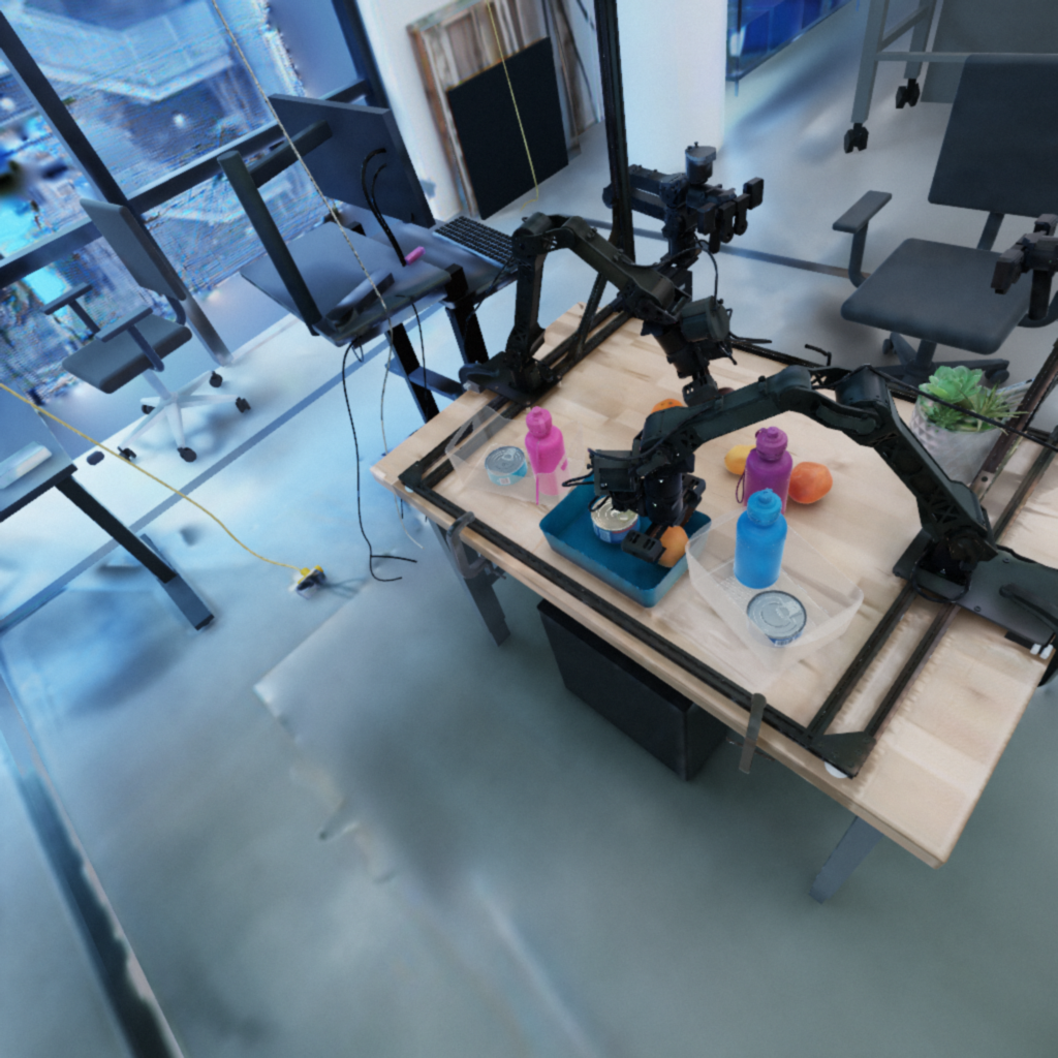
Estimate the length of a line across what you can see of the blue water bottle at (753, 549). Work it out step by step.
True span ≈ 7.0 cm
Edge pixels: (734, 548), (782, 551)
Apparent span = sqrt((782 - 734)^2 + (551 - 548)^2) = 48 px
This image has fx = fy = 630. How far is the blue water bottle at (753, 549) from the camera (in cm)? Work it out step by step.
Depth = focal length * true span / apparent span = 630 * 7.0 / 48 = 91.9 cm
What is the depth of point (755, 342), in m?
1.10
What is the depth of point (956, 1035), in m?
1.25
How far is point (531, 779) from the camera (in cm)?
173.8
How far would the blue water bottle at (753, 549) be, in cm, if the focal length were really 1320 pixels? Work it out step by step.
Depth = focal length * true span / apparent span = 1320 * 7.0 / 48 = 192.5 cm
